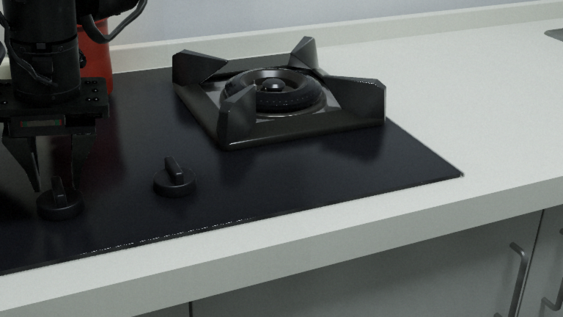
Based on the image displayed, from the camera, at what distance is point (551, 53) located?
1130 millimetres

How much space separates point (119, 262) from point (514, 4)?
99.9 cm

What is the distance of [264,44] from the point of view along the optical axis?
1083 millimetres

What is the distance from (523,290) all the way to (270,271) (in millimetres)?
401

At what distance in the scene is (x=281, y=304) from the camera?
0.674 m

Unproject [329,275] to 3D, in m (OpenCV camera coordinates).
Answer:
(0.050, 0.123, 0.684)

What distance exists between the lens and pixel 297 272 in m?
0.634

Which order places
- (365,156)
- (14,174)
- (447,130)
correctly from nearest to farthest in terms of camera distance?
(14,174) < (365,156) < (447,130)

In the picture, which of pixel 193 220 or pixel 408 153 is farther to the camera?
pixel 408 153

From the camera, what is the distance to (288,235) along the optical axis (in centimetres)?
62.0

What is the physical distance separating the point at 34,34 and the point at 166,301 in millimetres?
254

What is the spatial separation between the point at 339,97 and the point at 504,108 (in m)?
0.251

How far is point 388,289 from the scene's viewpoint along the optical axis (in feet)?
2.404

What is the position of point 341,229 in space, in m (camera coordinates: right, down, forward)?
(0.059, 0.069, 0.633)

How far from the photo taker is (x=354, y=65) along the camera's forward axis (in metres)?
1.051

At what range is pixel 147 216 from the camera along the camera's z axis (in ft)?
2.082

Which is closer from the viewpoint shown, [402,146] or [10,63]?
[10,63]
